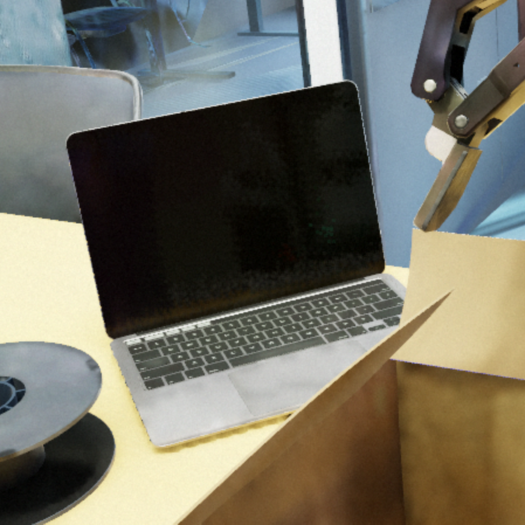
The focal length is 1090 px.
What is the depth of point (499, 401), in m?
0.526
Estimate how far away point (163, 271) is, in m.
1.093
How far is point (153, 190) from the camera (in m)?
1.079
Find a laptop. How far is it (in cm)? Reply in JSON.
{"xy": [246, 232], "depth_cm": 111.4}
